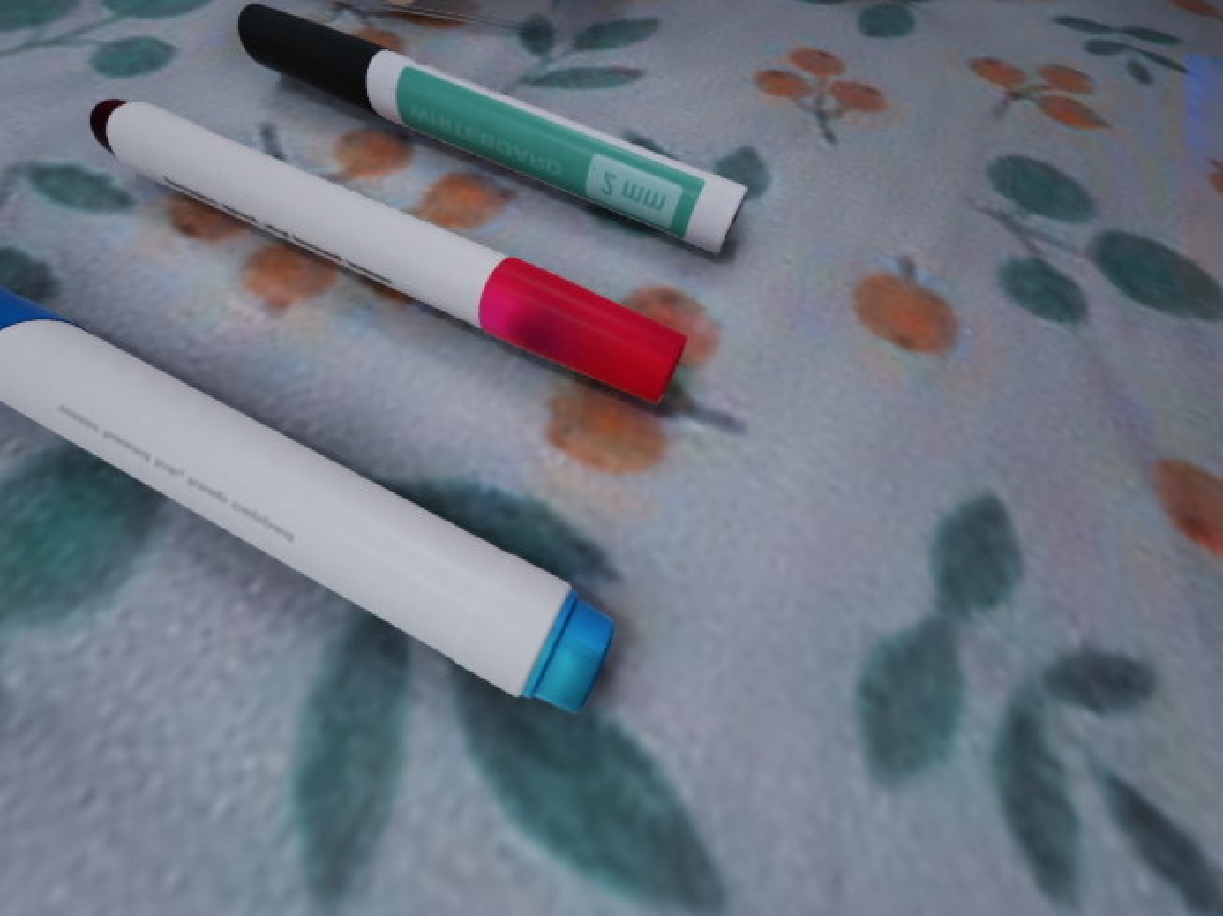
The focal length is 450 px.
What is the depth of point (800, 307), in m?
0.109
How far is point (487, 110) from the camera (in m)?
0.109
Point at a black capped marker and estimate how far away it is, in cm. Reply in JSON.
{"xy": [627, 170], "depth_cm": 10.5}
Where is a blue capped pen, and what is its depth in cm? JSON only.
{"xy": [136, 429], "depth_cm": 6.6}
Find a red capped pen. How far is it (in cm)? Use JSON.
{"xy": [163, 154], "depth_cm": 9.6}
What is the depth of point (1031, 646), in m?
0.077
